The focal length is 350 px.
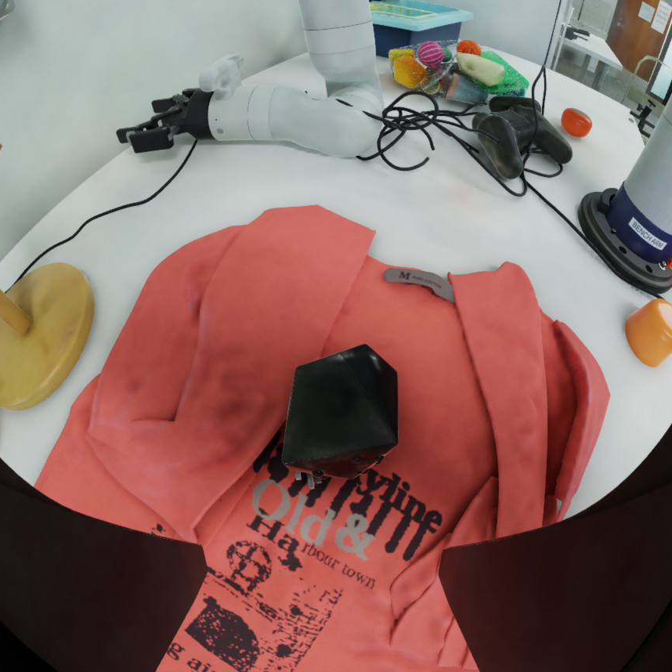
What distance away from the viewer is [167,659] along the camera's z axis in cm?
14.0

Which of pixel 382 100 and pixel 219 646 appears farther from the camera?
pixel 382 100

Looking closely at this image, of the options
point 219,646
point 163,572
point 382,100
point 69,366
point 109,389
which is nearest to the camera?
point 163,572

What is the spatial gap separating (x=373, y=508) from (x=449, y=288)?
17.2 centimetres

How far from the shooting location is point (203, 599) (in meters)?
0.164

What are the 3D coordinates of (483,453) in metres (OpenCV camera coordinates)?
(0.095, 0.076, 0.206)

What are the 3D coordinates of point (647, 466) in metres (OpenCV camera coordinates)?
(0.036, 0.016, 0.028)

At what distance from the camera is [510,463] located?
0.618ft

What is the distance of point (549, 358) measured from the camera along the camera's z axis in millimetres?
236

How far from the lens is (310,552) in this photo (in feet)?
0.604

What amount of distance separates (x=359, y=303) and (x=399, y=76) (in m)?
0.476

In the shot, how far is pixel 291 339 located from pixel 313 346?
16 mm

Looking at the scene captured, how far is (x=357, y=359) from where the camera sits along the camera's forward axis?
18.8 centimetres

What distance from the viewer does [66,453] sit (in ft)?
0.667

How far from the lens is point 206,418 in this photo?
20.4cm

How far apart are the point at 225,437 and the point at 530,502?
0.191m

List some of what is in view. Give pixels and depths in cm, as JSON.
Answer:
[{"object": "black faceted block", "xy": [351, 392], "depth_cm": 17.9}, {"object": "red toy tomato", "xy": [575, 118], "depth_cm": 40.4}, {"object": "wooden mug tree", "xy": [55, 338], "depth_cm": 24.0}, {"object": "orange cup", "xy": [664, 330], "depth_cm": 21.1}, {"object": "black cable", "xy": [161, 188], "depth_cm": 35.2}]

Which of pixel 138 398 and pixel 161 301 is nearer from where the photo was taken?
pixel 138 398
